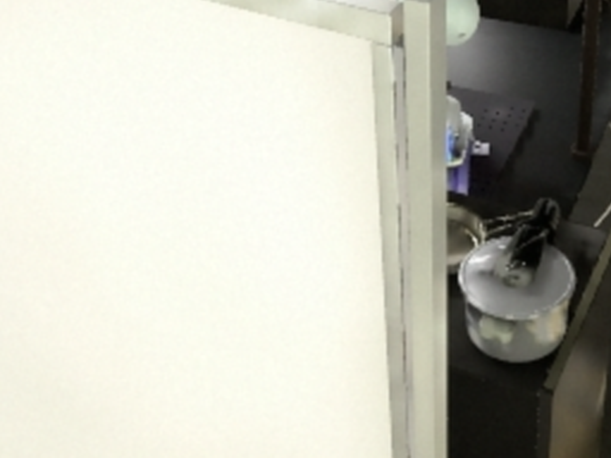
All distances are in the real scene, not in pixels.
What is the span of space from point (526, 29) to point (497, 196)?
0.616 meters

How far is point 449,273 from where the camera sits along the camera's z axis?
4.885 ft

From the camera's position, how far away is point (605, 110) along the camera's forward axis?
246.7 cm

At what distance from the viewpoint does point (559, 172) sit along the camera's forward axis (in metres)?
2.326

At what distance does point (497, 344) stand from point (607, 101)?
50.14 inches

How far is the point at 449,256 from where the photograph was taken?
1.519 meters

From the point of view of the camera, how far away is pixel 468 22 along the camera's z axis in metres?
2.007

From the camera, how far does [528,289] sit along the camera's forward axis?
133.2cm

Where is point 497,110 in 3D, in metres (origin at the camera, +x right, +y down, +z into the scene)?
(0.404, -0.247, 2.474)

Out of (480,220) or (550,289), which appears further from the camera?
(480,220)

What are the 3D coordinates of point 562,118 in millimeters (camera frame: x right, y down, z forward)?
(538, -231, 2461)

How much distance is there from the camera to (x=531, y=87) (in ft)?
8.384

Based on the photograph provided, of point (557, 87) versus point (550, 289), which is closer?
point (550, 289)

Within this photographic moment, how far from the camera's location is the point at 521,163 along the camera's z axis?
2.359 metres

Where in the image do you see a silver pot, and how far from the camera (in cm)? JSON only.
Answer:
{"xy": [478, 323], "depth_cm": 136.1}

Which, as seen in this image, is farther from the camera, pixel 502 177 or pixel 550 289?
pixel 502 177

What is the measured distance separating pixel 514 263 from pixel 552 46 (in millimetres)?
1435

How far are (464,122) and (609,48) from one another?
51.4 cm
